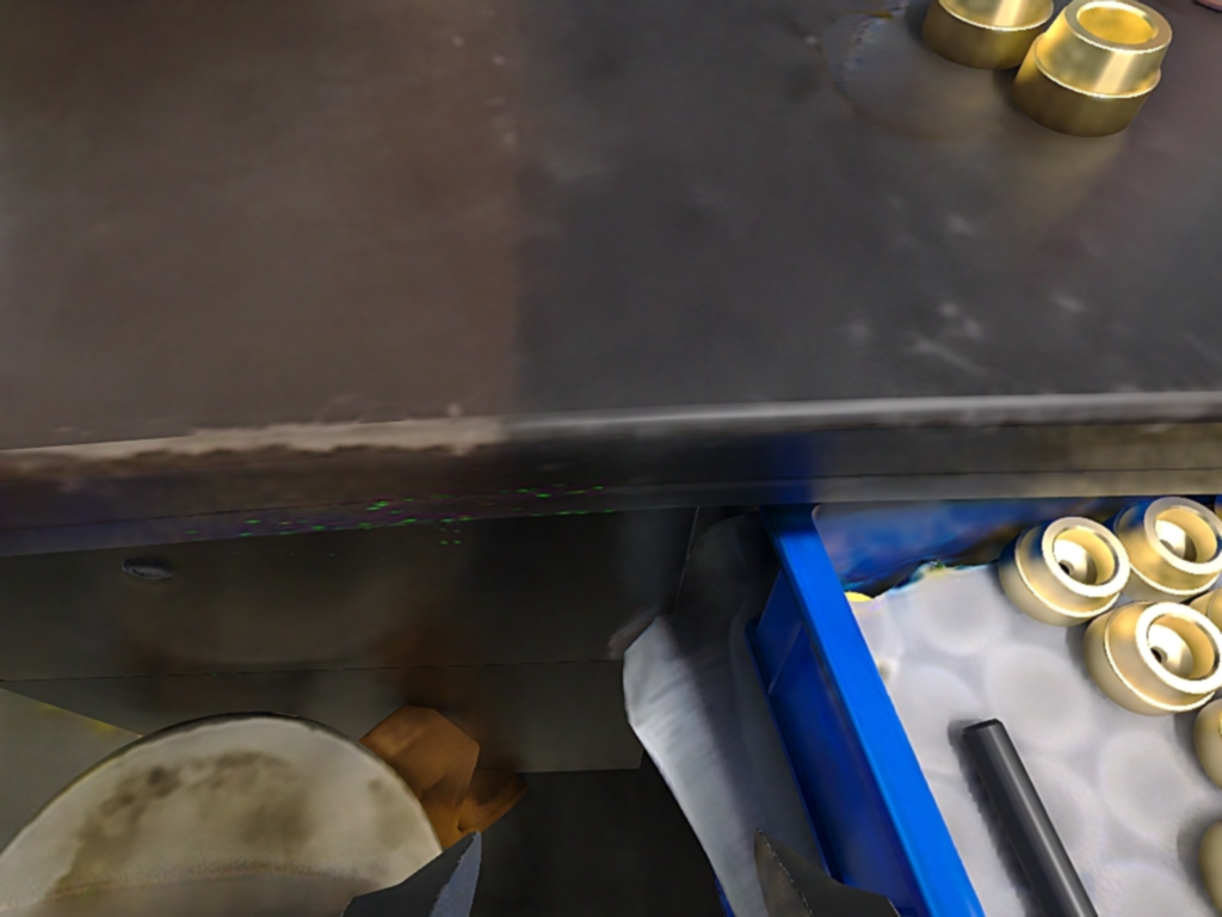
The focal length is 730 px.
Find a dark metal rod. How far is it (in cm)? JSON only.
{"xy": [1049, 850], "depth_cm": 23.9}
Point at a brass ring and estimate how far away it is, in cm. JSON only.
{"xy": [1090, 57], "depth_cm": 22.6}
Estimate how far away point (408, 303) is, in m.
0.204
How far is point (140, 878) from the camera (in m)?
0.410
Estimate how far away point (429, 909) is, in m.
0.102
